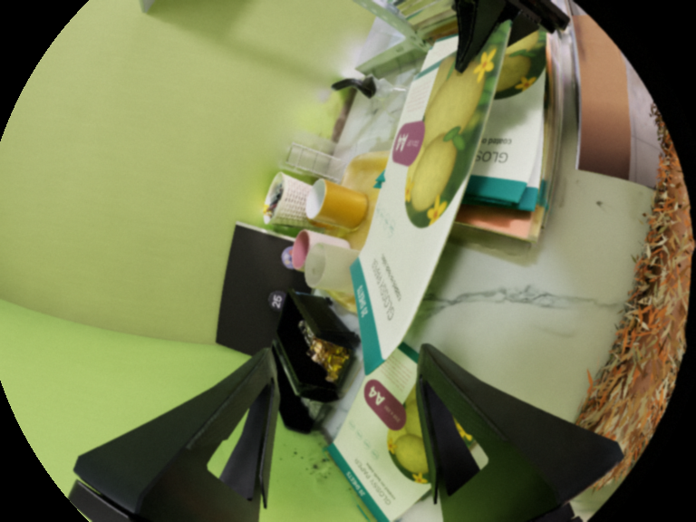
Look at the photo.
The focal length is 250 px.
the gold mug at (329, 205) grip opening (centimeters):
8.6
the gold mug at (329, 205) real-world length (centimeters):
12.7
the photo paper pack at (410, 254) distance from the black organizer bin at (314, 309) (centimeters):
33.9
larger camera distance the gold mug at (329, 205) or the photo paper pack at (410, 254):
gold mug
